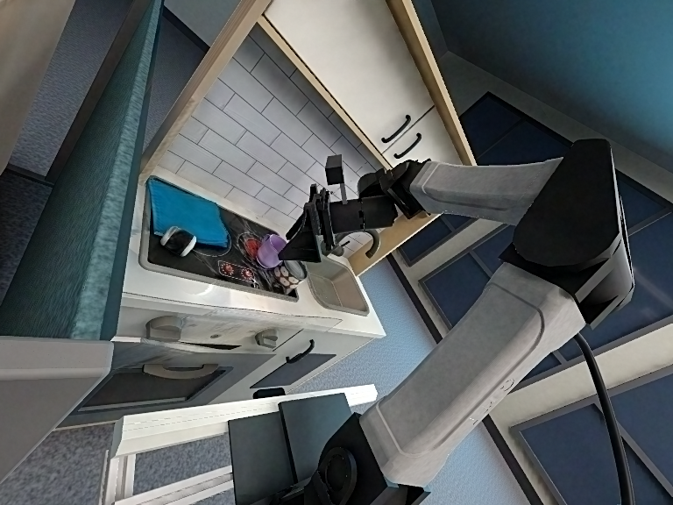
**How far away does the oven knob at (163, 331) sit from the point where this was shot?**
355 millimetres

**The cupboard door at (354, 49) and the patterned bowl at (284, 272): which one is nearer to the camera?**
the cupboard door

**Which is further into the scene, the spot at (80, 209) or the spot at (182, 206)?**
the spot at (182, 206)

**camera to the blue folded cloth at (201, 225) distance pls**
431 millimetres

